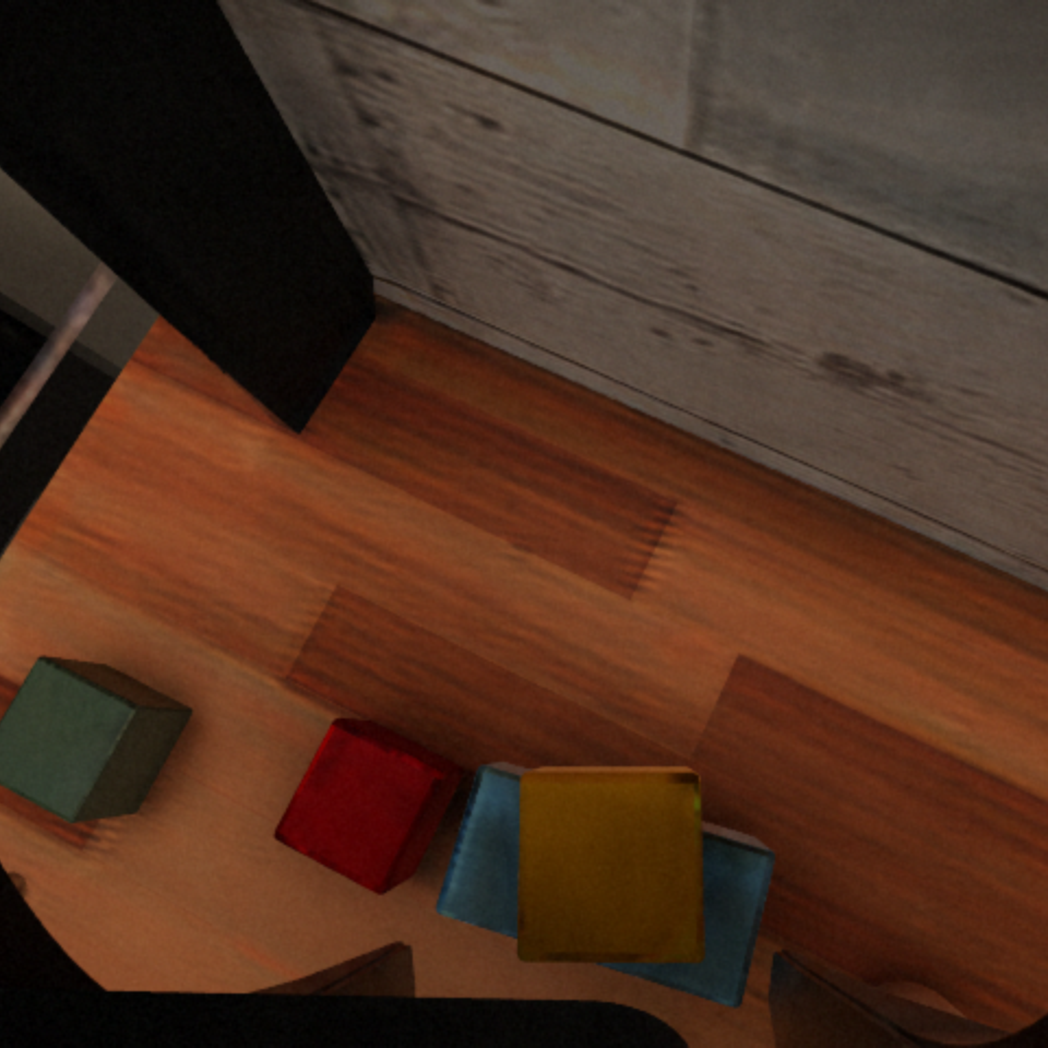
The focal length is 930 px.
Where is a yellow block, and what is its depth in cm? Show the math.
Pixel: (608, 880)
Edges: (611, 766), (611, 962)
Span in pixels = 962 - 766 = 196 px
True span ≈ 3.0 cm
Depth = focal length × true span / span in pixels = 930 × 3.0 / 196 = 14.2 cm
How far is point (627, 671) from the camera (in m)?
0.243
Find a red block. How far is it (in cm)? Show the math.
Pixel: (374, 824)
Edges: (335, 871), (402, 735)
Span in pixels = √((402 - 335)² + (871 - 735)²) = 152 px
True span ≈ 3.6 cm
Depth = focal length × true span / span in pixels = 930 × 3.6 / 152 = 22.0 cm
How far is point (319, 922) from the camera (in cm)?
23.2
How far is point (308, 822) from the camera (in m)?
0.209
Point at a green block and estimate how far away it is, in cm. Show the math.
Pixel: (75, 708)
Edges: (12, 700), (155, 779)
Span in pixels = √((155 - 12)² + (779 - 700)²) = 163 px
True span ≈ 3.9 cm
Depth = focal length × true span / span in pixels = 930 × 3.9 / 163 = 22.3 cm
